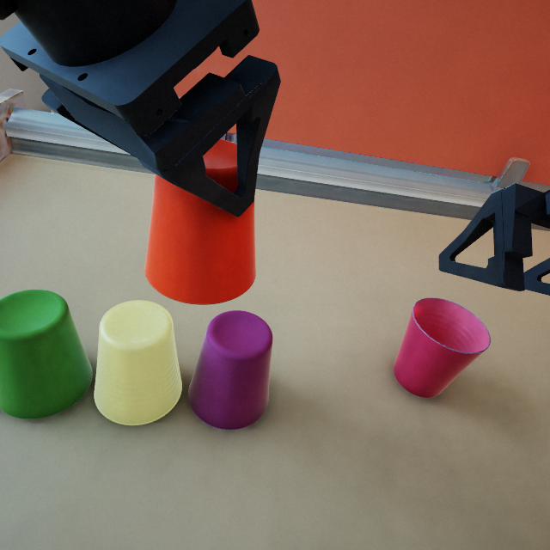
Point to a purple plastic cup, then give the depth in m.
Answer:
[219, 391], 0.326 m

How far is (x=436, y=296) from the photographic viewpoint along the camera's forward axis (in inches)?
22.46

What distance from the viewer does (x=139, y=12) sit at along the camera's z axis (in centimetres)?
13.5

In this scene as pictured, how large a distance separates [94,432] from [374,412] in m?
0.256

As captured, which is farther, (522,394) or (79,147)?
(79,147)

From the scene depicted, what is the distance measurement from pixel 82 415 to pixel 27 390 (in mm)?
50

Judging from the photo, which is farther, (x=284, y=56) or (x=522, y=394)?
(x=284, y=56)

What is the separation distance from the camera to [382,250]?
64.8cm

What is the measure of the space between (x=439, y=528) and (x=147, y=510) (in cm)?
22.7

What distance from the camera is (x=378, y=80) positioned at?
69.2 centimetres

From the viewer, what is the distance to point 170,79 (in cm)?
13.1

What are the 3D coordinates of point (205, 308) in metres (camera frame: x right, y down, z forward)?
(-0.081, 0.039, 0.465)

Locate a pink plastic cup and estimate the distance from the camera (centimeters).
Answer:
(448,344), 43.1 centimeters

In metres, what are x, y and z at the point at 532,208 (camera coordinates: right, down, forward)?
(0.168, -0.043, 0.257)

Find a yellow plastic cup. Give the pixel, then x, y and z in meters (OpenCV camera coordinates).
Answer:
[145,377], at (-0.102, 0.081, 0.311)

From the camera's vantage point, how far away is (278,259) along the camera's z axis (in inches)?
22.56

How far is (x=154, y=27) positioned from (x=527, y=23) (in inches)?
29.96

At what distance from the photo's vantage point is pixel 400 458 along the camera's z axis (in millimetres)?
357

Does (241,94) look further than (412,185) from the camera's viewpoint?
No

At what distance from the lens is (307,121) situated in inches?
28.68
